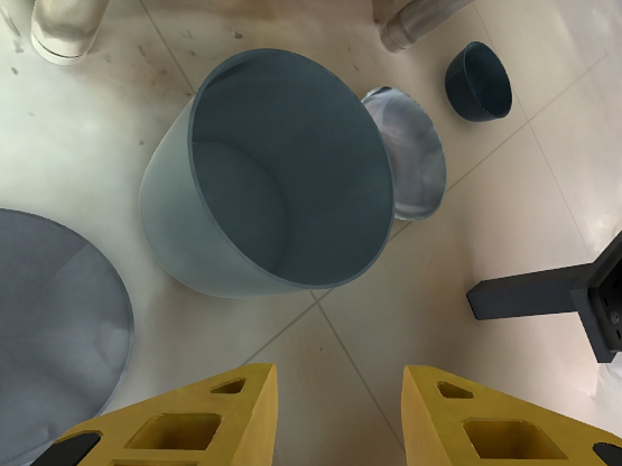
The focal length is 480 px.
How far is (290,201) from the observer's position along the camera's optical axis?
49.7cm

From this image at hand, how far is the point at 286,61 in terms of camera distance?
0.367 metres

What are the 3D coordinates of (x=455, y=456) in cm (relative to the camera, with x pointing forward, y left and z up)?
(6.0, -1.9, -2.9)

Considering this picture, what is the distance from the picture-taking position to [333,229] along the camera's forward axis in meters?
0.445

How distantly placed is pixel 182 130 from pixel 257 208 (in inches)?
7.01

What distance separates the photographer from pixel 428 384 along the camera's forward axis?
8.1 centimetres

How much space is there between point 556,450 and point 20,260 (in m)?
0.378

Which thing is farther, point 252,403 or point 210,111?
point 210,111

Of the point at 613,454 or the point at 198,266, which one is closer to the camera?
the point at 613,454

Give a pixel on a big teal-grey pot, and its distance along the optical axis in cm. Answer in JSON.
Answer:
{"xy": [230, 215], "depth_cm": 46.2}

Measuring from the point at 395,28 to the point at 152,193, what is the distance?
433 mm

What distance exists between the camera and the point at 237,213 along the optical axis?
46.7 centimetres

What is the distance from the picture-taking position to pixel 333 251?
0.427 meters

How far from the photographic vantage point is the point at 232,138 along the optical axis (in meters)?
0.472

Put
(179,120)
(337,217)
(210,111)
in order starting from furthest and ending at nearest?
(337,217) → (210,111) → (179,120)

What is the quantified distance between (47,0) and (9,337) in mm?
235

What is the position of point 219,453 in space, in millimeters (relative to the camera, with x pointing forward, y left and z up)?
(62, 12, -29)

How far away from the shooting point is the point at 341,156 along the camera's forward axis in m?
0.436
